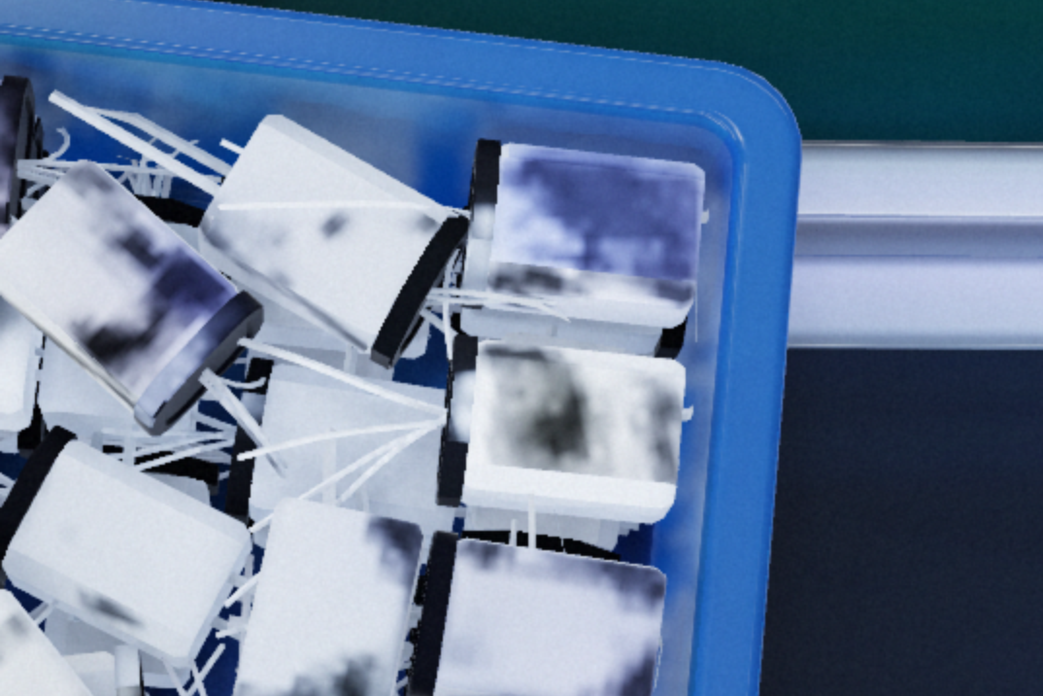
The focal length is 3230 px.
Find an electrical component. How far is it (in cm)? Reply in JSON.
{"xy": [643, 214], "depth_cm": 57.9}
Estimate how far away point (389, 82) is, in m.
0.574
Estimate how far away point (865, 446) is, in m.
0.649
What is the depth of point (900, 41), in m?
0.676
